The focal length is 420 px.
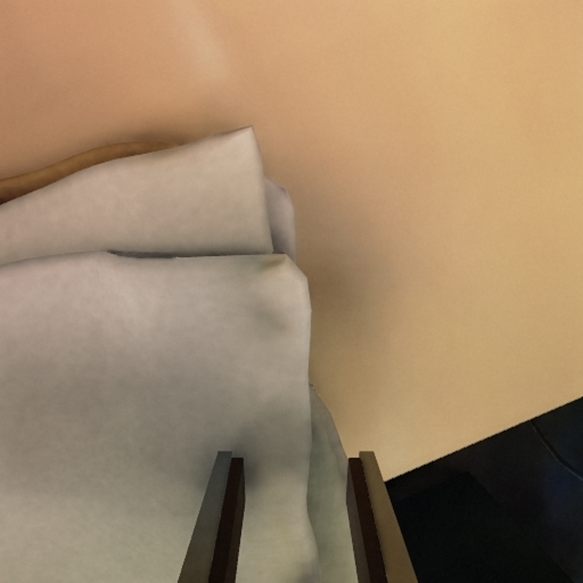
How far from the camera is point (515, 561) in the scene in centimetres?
95.7

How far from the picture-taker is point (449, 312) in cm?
23.6

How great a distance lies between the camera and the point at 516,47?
20.8 centimetres

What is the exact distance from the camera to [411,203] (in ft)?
0.708

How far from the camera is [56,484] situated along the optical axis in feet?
0.410

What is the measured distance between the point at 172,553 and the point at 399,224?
0.563 feet

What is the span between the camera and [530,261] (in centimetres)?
23.9

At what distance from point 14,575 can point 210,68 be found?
0.201m

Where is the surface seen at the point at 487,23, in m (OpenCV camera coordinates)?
(0.095, -0.129, 0.202)

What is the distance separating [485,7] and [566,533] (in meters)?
1.732

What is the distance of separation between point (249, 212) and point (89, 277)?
0.155 ft

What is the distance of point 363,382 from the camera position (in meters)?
0.235

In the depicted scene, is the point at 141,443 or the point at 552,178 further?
the point at 552,178

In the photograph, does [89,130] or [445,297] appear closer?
[89,130]

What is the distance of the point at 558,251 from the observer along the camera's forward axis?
9.51 inches

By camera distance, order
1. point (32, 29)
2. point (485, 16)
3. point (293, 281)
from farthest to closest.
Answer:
point (485, 16), point (32, 29), point (293, 281)

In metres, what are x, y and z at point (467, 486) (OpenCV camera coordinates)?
(0.496, 0.550, 1.182)

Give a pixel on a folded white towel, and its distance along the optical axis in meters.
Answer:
[161,206], 0.112 meters
